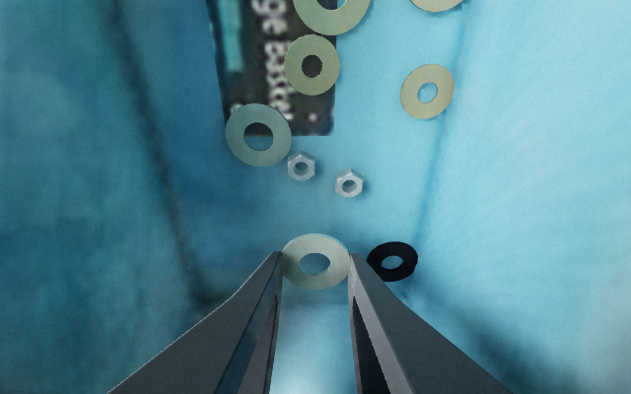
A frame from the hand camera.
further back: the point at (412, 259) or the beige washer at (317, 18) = The point at (412, 259).
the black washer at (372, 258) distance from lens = 13cm.
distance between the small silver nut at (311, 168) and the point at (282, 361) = 9cm.
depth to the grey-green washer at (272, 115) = 10cm.
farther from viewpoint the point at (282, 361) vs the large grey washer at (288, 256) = The point at (282, 361).
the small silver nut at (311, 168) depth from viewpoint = 11cm.
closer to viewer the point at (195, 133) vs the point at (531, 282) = The point at (531, 282).
